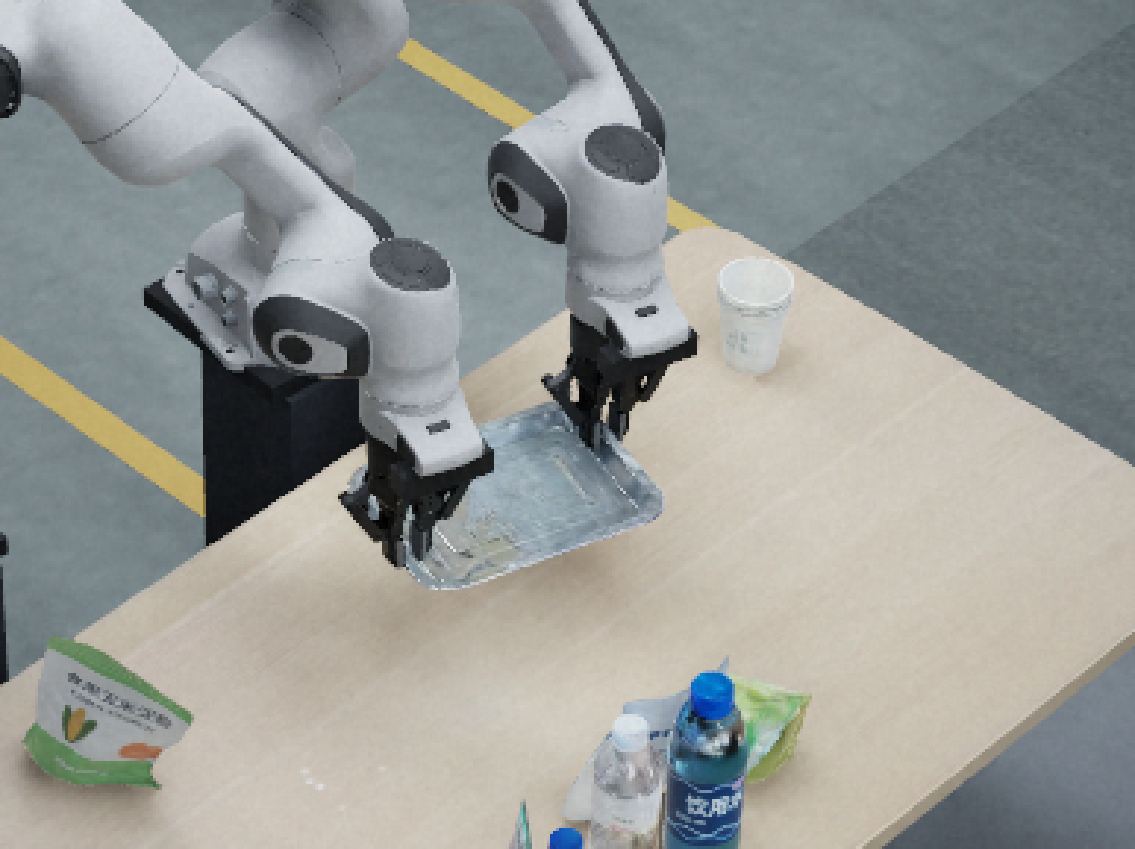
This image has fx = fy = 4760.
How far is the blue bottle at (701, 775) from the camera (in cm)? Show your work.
Physical span ≈ 6.6 cm
Edges: (668, 773), (743, 778)
Span in pixels = √((743 − 668)² + (778 − 773)²) = 75 px
Depth = focal length × physical span / span in pixels = 4760 × 6.6 / 75 = 418.9 cm
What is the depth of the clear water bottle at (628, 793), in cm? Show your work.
Physical span ≈ 6.0 cm
Edges: (591, 793), (661, 793)
Span in pixels = 661 − 591 = 70 px
Depth = focal length × physical span / span in pixels = 4760 × 6.0 / 70 = 408.0 cm
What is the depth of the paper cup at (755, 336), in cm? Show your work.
Physical span ≈ 5.9 cm
Edges: (723, 333), (782, 340)
Span in pixels = √((782 − 723)² + (340 − 333)²) = 59 px
Depth = focal length × physical span / span in pixels = 4760 × 5.9 / 59 = 476.0 cm
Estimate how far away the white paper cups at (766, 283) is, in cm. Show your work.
Physical span ≈ 7.1 cm
Edges: (721, 283), (793, 283)
Span in pixels = 793 − 721 = 72 px
Depth = focal length × physical span / span in pixels = 4760 × 7.1 / 72 = 469.4 cm
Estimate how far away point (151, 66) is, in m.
4.02
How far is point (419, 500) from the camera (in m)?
4.27
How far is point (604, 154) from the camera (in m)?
4.22
